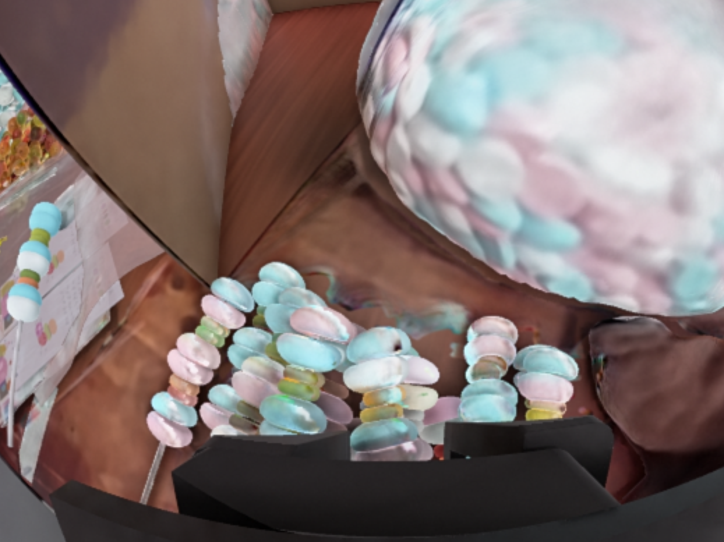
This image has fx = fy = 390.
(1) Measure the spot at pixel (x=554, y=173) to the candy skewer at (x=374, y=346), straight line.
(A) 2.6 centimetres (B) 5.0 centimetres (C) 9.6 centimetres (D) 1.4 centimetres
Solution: (C)
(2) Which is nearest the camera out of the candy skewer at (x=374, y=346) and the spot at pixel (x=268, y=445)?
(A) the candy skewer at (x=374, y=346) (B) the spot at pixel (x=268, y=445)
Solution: (B)
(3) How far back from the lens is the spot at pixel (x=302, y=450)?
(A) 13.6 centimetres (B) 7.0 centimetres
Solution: (B)
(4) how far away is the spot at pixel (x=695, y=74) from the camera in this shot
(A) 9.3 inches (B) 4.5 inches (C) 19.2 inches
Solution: (B)
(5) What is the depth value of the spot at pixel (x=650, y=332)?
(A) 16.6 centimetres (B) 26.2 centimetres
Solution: (A)
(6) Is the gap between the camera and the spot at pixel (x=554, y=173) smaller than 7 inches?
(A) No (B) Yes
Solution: (B)
